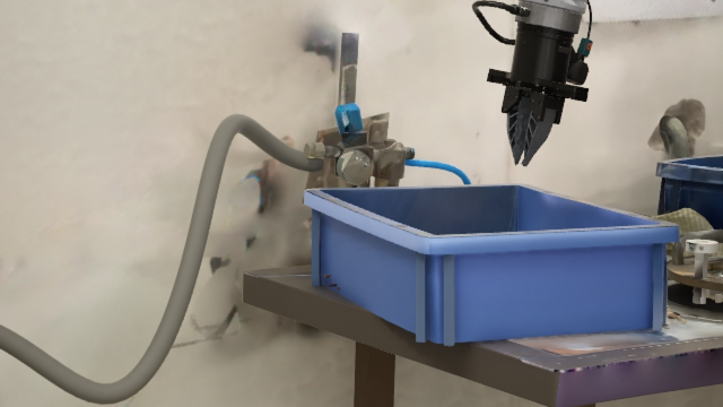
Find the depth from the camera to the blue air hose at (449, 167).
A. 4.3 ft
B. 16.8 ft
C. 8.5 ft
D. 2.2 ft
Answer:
C.
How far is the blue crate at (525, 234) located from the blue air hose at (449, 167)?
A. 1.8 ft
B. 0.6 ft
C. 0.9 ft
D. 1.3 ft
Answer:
A.
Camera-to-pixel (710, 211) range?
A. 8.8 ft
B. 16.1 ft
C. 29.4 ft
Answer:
A.
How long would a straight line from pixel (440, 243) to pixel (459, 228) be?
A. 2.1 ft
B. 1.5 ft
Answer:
B.
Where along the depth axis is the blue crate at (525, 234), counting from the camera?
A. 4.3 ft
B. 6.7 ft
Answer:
B.
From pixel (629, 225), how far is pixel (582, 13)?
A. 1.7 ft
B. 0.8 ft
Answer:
B.
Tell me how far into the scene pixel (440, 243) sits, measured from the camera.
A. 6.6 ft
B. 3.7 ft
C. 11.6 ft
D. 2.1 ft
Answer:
A.
